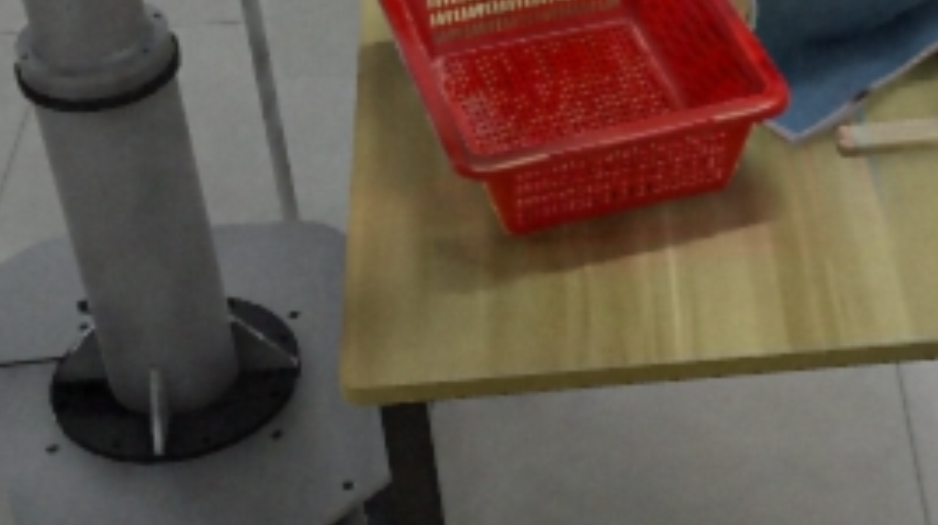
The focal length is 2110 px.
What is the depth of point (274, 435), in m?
2.095
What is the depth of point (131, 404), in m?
2.107
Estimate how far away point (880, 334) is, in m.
1.552
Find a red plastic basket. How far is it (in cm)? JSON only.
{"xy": [670, 26], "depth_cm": 180.5}
